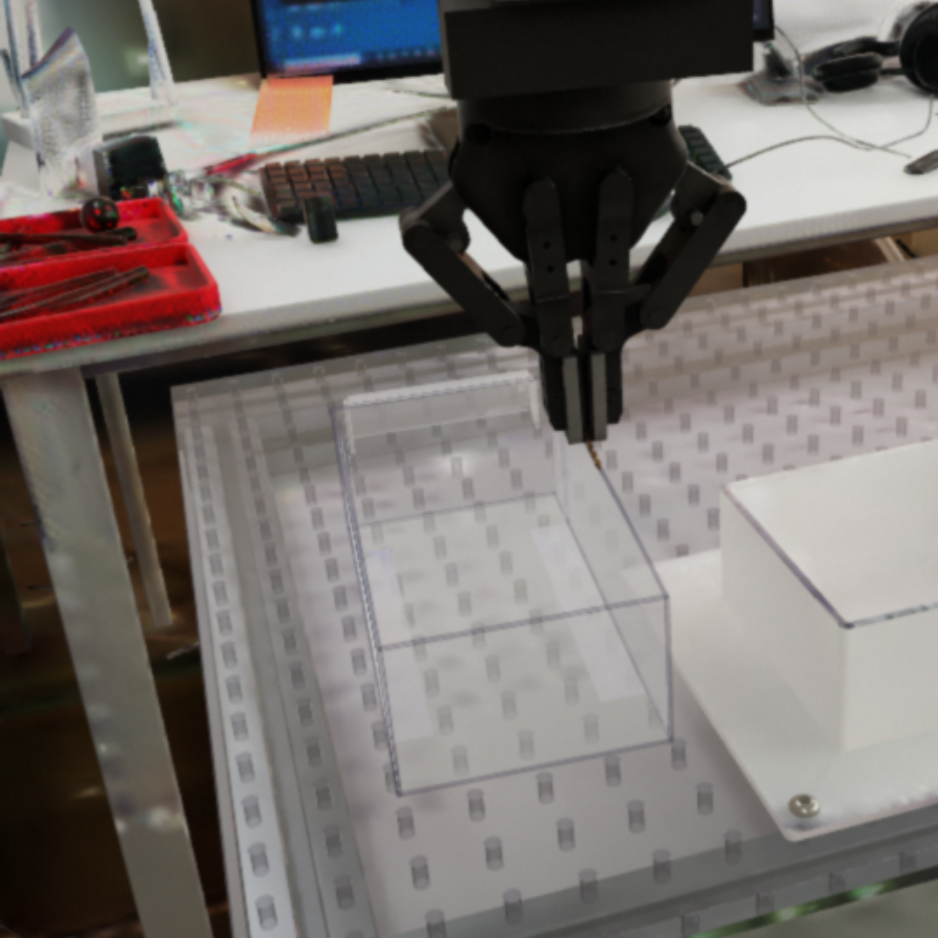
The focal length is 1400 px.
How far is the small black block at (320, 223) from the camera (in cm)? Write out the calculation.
Actual size ~ 4.5 cm
Edge pixels: (315, 192), (324, 244)
Apparent size = sqrt((324 - 315)**2 + (244 - 192)**2) = 53 px
Depth = focal length * actual size / apparent size = 1400 * 4.5 / 53 = 118.9 cm
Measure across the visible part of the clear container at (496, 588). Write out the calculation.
Actual size ~ 10.5 cm
Edge pixels: (361, 599), (644, 547)
Apparent size = sqrt((644 - 361)**2 + (599 - 547)**2) = 288 px
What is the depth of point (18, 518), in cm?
229.8
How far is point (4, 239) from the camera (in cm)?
123.7
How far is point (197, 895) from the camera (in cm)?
133.7
